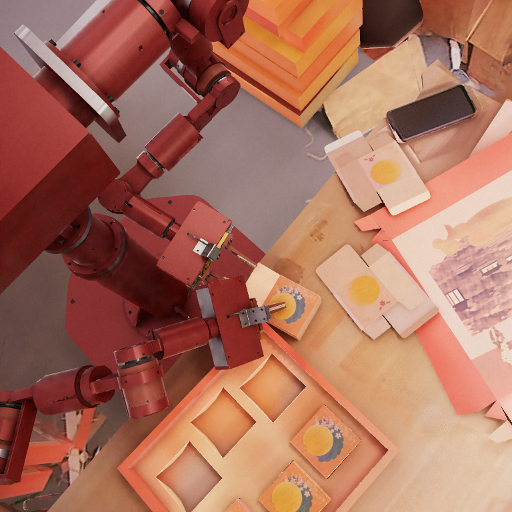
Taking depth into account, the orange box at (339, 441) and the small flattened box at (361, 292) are 267 mm apart.
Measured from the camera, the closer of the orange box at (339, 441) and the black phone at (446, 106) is the orange box.
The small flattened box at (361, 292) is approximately 130 mm in width.
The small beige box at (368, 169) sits 1163 mm from the camera.
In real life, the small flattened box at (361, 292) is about 200 mm long.
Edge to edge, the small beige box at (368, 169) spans 130 mm.
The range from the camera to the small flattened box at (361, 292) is 1097 mm.
